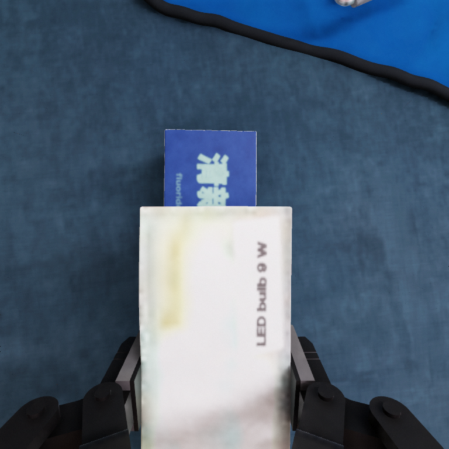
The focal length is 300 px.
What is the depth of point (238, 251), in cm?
11.2
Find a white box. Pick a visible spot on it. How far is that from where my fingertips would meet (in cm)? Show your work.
Where the fingertips would meet: at (217, 345), depth: about 14.0 cm
White box: at (227, 386), depth: about 11.3 cm
Forward = object depth - fingertip depth = 11.3 - 14.0 = -2.7 cm
Right of the fingertips: about 0.5 cm
Down from the fingertips: about 0.4 cm
Straight-line distance = sqrt(forward^2 + right^2 + down^2) = sqrt((-2.7)^2 + 0.5^2 + 0.4^2) = 2.8 cm
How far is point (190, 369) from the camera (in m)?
0.11
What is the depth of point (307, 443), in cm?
7.6
